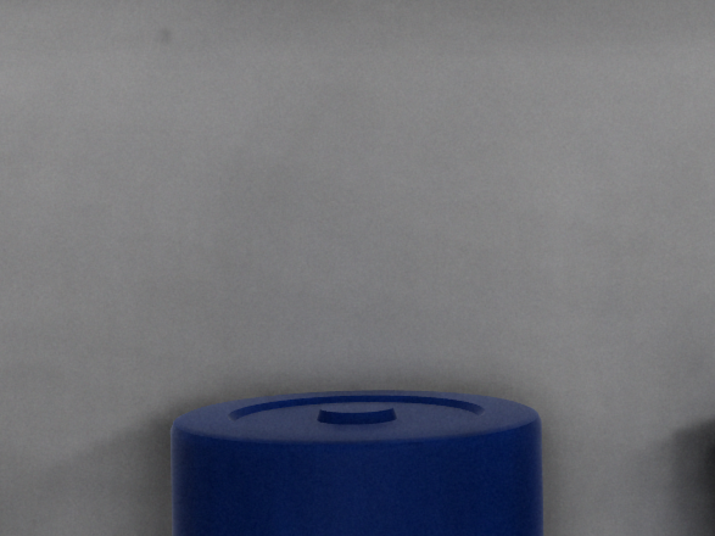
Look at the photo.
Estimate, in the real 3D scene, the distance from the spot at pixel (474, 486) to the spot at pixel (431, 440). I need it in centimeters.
0.5 cm

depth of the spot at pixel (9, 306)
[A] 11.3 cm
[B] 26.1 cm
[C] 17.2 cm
A

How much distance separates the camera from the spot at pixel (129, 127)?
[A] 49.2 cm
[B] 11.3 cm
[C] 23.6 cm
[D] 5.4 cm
B

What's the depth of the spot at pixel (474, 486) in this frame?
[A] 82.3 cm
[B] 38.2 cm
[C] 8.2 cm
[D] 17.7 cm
C

